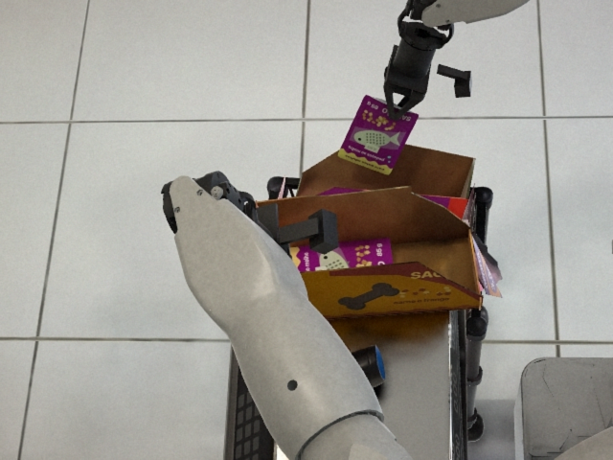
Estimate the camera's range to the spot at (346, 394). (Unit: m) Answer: 1.11m
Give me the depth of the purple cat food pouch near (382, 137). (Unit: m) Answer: 2.03m
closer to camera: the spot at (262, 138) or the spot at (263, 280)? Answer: The spot at (263, 280)
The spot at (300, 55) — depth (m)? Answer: 3.01m
